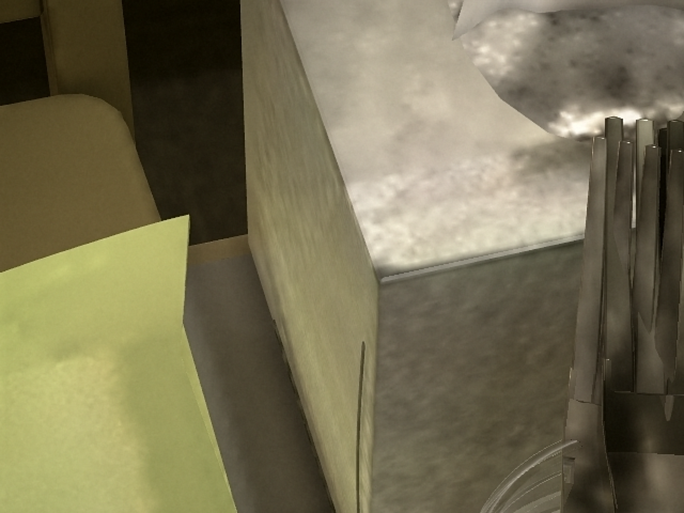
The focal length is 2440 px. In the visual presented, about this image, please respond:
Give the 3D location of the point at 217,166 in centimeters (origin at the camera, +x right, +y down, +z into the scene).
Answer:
(-8.2, -5.9, 160.2)

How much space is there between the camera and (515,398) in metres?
0.493

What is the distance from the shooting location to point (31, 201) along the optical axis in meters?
1.009

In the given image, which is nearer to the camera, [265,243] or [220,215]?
[265,243]

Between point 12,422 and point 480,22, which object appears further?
point 12,422

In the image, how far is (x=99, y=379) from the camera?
21.90 inches

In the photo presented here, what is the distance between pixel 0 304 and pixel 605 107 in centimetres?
16.7

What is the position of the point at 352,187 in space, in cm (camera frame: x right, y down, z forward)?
(0.2, -1.3, 46.2)

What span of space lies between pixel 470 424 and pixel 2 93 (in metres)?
1.178

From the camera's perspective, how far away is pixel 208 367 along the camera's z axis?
0.591m

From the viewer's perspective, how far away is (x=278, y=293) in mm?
578

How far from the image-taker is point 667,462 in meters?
0.414

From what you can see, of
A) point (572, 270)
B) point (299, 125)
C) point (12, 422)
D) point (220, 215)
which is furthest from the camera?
point (220, 215)

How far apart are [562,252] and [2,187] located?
0.587 m

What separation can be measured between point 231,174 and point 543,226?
1.147 m

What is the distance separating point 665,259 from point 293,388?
0.607 feet

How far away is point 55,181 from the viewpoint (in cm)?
101.6

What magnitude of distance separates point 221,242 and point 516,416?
13.8 cm

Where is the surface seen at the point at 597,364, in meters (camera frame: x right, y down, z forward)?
(0.044, 0.018, 0.416)

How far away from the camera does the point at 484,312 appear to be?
0.465m

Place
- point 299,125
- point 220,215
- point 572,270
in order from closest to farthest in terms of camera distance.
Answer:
point 572,270 < point 299,125 < point 220,215

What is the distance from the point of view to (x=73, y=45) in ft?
3.381

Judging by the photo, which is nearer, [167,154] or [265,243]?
[265,243]
